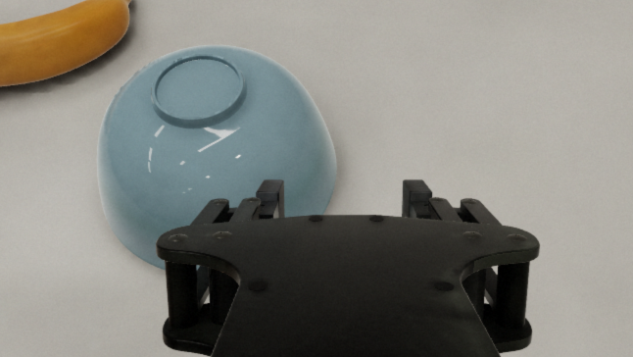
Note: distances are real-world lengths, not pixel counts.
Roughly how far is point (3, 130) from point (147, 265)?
5.98 inches

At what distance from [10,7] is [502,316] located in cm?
46.2

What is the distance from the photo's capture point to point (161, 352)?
0.280 m

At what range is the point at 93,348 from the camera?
0.282 meters

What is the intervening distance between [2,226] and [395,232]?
28.4 centimetres

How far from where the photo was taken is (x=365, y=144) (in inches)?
13.94

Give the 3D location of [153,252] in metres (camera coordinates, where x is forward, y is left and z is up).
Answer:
(0.296, 0.089, -0.040)

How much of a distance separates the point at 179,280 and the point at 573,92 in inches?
13.43

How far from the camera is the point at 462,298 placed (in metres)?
0.095

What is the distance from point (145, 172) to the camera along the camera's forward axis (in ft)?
0.891

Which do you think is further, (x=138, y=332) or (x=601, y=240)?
(x=601, y=240)

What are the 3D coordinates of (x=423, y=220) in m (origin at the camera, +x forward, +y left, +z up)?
(0.139, -0.028, -0.011)

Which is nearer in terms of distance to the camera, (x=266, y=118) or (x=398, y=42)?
(x=266, y=118)

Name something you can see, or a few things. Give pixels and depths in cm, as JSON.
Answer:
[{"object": "yellow banana", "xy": [87, 36], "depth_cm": 37.8}]

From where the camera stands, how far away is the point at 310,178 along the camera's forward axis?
11.76 inches

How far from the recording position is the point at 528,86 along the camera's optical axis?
38.1cm

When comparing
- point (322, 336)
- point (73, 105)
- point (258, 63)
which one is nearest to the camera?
point (322, 336)

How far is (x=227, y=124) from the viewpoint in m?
0.275
